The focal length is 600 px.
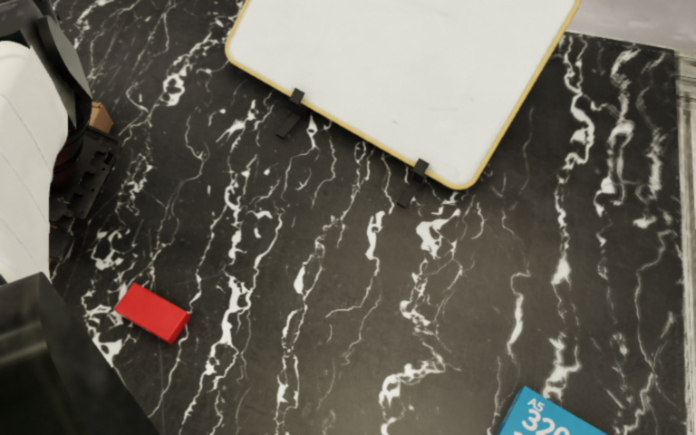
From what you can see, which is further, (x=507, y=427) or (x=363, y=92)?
(x=363, y=92)

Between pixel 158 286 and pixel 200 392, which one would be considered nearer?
pixel 200 392

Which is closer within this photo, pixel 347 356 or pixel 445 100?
pixel 347 356

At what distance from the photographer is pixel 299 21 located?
24.05 inches

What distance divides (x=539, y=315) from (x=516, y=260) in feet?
0.183

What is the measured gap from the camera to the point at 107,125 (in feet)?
2.031

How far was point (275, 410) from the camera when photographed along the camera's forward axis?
1.649 feet

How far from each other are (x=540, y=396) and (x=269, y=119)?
1.235 feet

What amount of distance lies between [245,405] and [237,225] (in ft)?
0.556

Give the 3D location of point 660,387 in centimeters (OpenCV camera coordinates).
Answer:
(26.7, 14.5, 51.4)

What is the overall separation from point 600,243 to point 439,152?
0.176 meters

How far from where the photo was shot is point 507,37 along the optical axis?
55.1 centimetres

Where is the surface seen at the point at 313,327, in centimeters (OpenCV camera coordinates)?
(-3.1, 9.8, 53.5)

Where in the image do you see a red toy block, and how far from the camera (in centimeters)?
(169, 320), 52.2 centimeters

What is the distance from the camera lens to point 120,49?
679 millimetres

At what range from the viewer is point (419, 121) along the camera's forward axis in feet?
1.896

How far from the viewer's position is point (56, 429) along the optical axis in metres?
0.138

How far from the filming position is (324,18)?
0.603 metres
